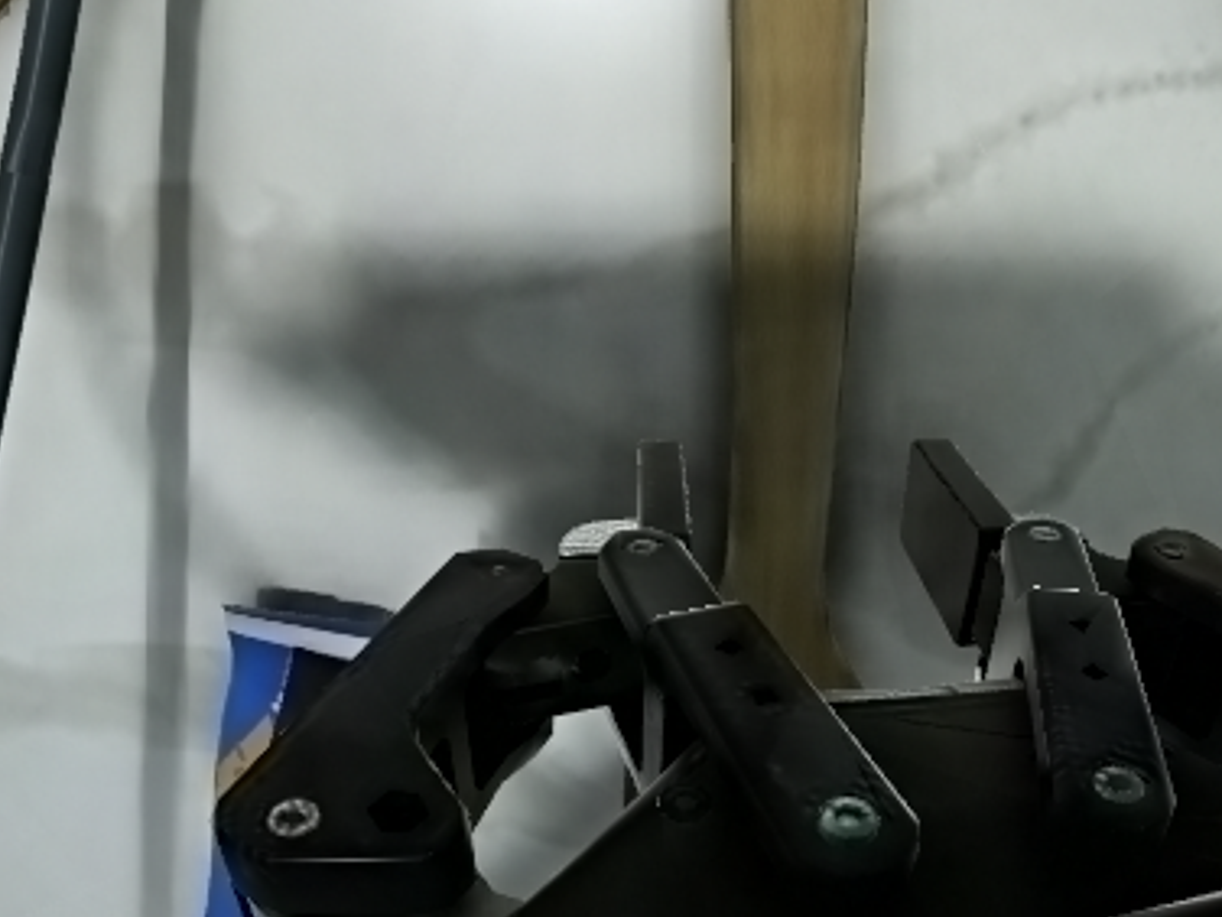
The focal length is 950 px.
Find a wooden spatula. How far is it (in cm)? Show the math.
Pixel: (797, 199)
Endpoints: (732, 147), (861, 147)
Apparent size = 861 - 732 = 129 px
Actual size ~ 2.2 cm
Distance from the camera = focal length * actual size / apparent size = 950 * 2.2 / 129 = 16.2 cm
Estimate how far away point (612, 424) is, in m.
0.18
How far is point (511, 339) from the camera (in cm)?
17.2
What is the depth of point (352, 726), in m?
0.09
